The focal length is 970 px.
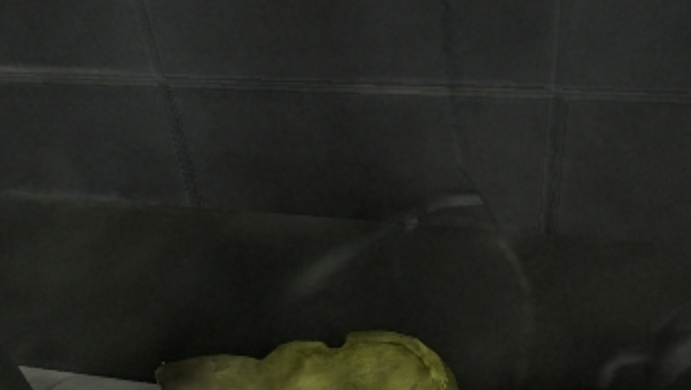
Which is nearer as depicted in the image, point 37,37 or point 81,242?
point 37,37

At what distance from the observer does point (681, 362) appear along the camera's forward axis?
8.94 inches

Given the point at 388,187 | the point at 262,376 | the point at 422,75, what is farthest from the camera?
the point at 388,187

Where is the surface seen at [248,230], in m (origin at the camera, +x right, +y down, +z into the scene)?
(-0.027, 0.010, 0.271)

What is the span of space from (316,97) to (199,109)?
0.032 m

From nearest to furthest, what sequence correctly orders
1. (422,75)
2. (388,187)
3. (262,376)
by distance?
(262,376), (422,75), (388,187)

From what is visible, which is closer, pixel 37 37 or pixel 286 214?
pixel 37 37

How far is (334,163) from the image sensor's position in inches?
10.10

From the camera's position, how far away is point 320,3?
222mm

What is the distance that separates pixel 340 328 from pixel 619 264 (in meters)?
0.072

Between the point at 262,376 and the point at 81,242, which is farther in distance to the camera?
the point at 81,242

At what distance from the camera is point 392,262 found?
257 mm

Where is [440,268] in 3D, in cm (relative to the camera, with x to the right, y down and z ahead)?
(2.5, 1.9, 25.4)

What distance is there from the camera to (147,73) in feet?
0.810

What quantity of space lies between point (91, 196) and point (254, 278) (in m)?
0.062

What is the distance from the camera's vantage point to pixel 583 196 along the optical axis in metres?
0.248

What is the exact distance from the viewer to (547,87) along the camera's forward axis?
22.7cm

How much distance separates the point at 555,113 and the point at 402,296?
0.059m

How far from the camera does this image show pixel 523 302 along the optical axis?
24.4 centimetres

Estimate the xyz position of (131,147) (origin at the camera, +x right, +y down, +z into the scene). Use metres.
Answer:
(-0.059, -0.013, 0.267)

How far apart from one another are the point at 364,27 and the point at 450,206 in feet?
0.193

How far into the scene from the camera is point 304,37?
230mm
